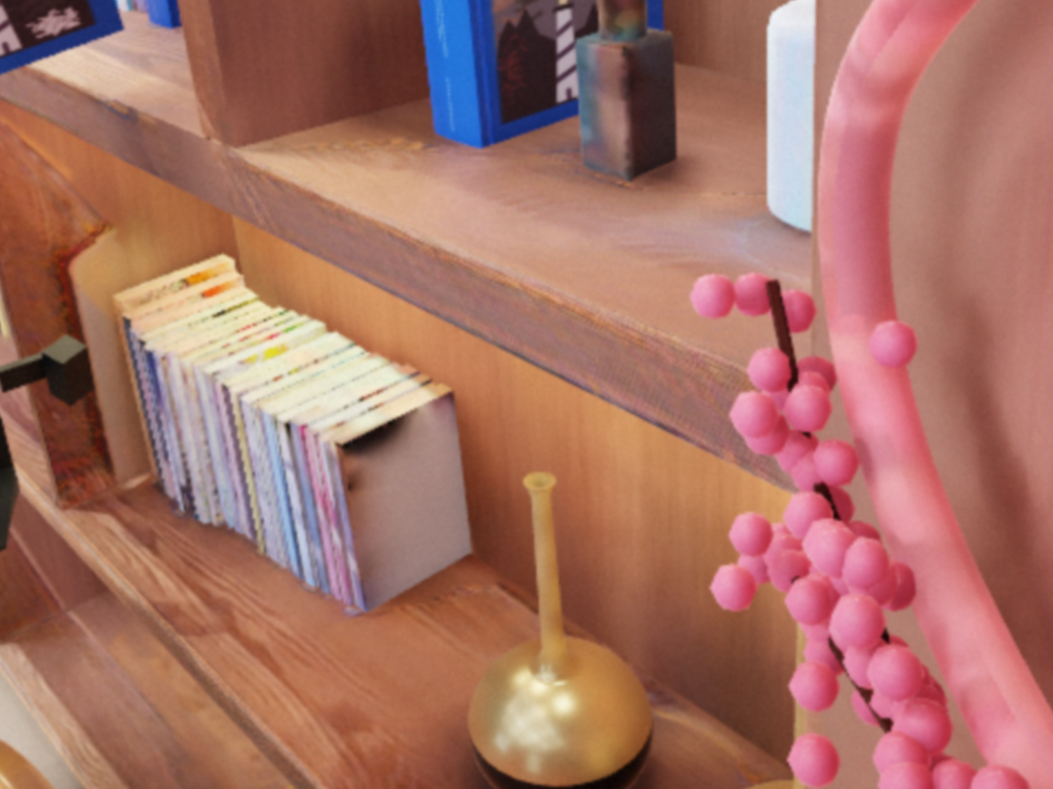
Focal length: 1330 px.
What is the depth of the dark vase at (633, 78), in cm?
71.3
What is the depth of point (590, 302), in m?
0.600
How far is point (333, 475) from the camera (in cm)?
126.5
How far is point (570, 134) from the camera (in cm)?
80.6
